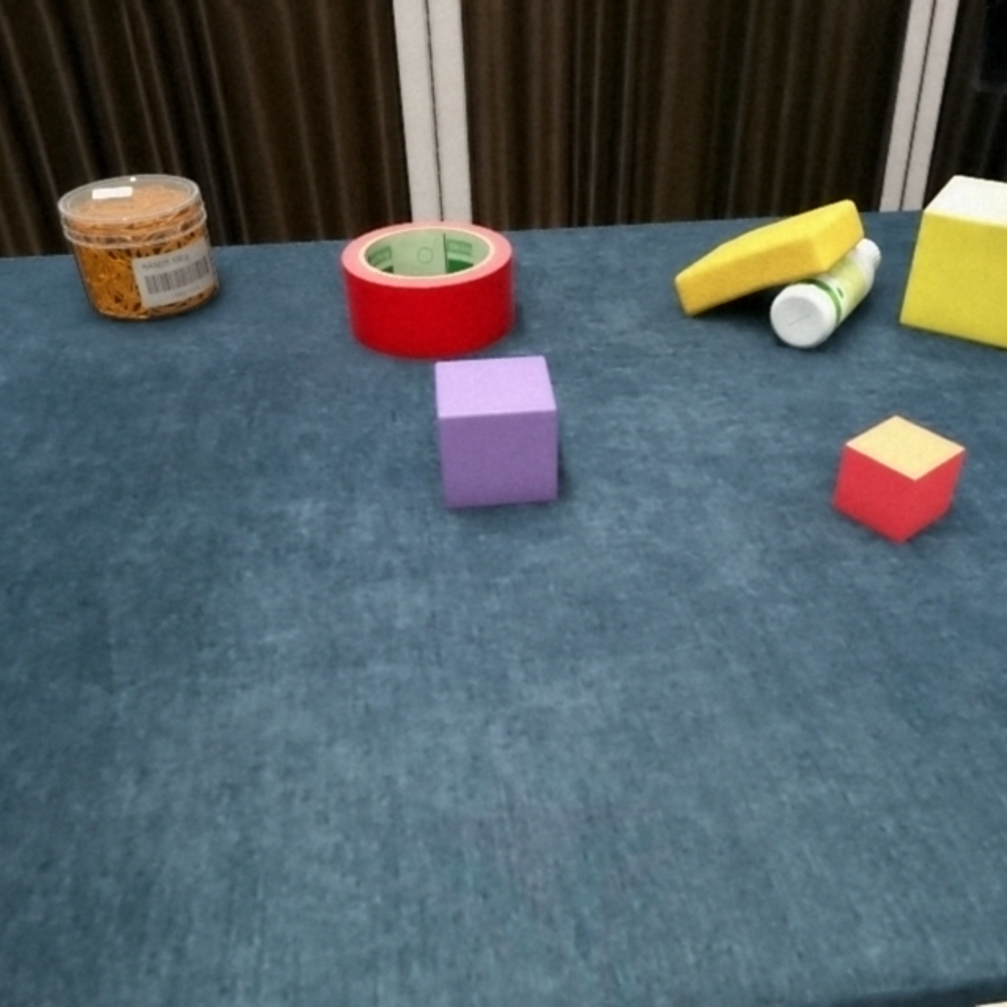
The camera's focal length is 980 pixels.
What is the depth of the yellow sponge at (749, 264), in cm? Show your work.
Actual size ≈ 11.5 cm
Opposite edges: (676, 289), (862, 227)
Size in the image = sqrt((862 - 676)^2 + (289 - 227)^2) = 196 px
Distance from the camera = focal length * actual size / size in the image = 980 * 11.5 / 196 = 57.5 cm
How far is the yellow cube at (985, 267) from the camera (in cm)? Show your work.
Actual size ≈ 9.7 cm
Opposite edges: (969, 339), (1005, 184)
Size in the image = sqrt((1005 - 969)^2 + (339 - 184)^2) = 159 px
Distance from the camera = focal length * actual size / size in the image = 980 * 9.7 / 159 = 59.8 cm
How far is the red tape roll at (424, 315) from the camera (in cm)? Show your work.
Actual size ≈ 9.7 cm
Opposite edges: (346, 293), (512, 287)
Size in the image = sqrt((512 - 346)^2 + (293 - 287)^2) = 166 px
Distance from the camera = focal length * actual size / size in the image = 980 * 9.7 / 166 = 57.3 cm
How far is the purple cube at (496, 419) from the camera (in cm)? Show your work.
Actual size ≈ 6.9 cm
Opposite edges: (492, 358), (503, 504)
Size in the image = sqrt((503 - 492)^2 + (504 - 358)^2) = 146 px
Distance from the camera = focal length * actual size / size in the image = 980 * 6.9 / 146 = 46.3 cm
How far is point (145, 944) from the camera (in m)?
0.283
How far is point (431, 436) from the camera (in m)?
0.503
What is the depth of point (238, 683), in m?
0.365
